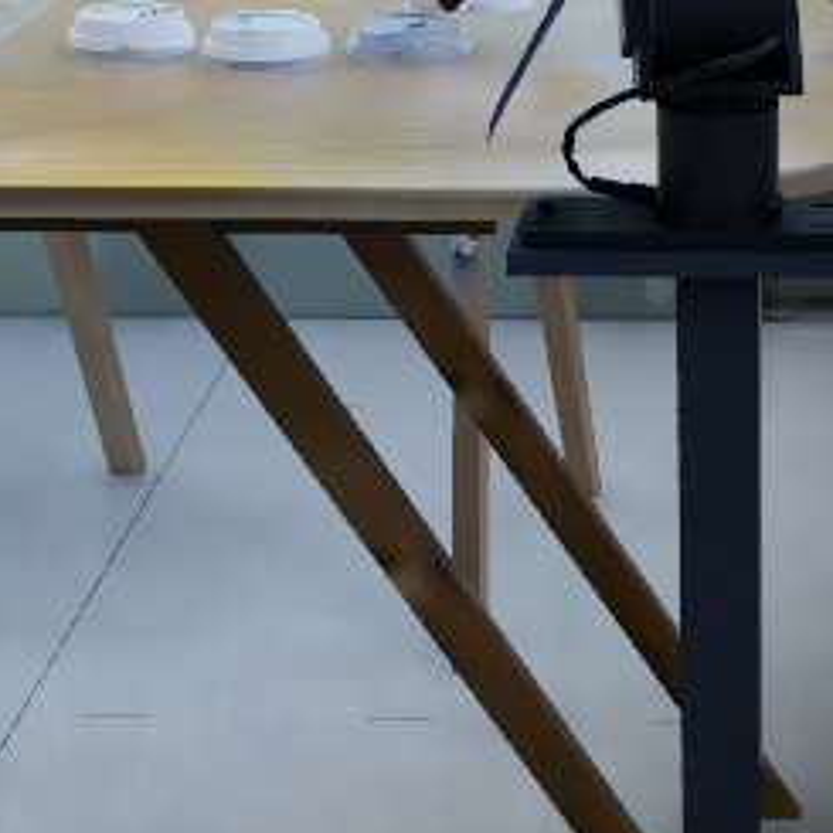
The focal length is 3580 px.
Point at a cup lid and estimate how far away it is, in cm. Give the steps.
Location: (249, 32)
Opposite edges: (208, 35), (325, 35)
Size in the image = 325 − 208 = 117 px
Actual size ≈ 7.4 cm
Distance from the camera = focal length × actual size / size in the image = 3580 × 7.4 / 117 = 226.4 cm
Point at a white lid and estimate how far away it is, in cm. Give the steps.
Location: (178, 32)
Opposite edges: (74, 25), (189, 25)
Size in the image = 189 − 74 = 115 px
Actual size ≈ 7.3 cm
Distance from the camera = focal length × actual size / size in the image = 3580 × 7.3 / 115 = 227.3 cm
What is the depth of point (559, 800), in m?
2.209
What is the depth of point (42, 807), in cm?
262.9
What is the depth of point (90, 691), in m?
2.840
